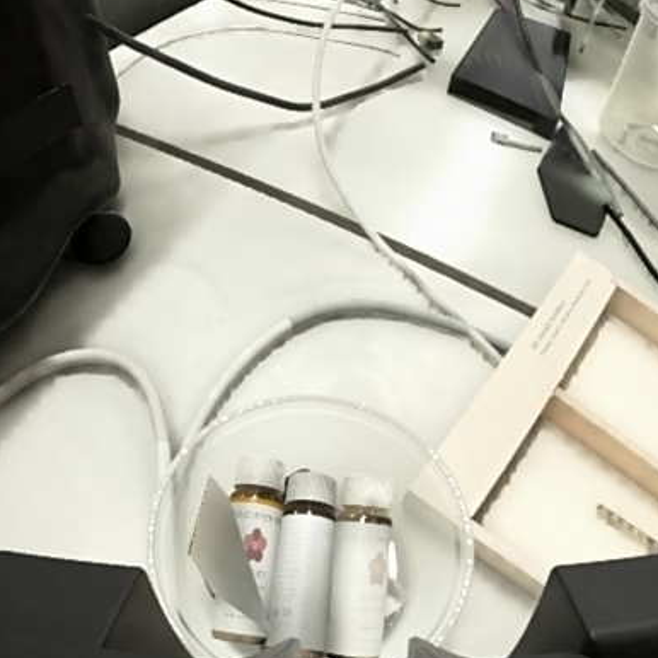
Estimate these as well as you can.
Seen from the camera, the flat black box at <527, 99> lies at a depth of 47 cm.
Out of the white cable at <55, 363> and the paper slip at <220, 563>, closest to the camera is the paper slip.
Measured from the camera, the surface at <273, 207> is 39 cm away.
Between the surface at <300, 577> and the surface at <645, 442>, the one more in the foreground is the surface at <300, 577>.
Comparing how far the small bottle at <362, 566> and the surface at <573, 213> are from the camera, the nearer is the small bottle at <362, 566>.
Looking at the surface at <348, 282> and the surface at <121, 428>, what sits nearer the lens is the surface at <121, 428>.
The picture puts the surface at <126, 183> at a depth of 40 cm.
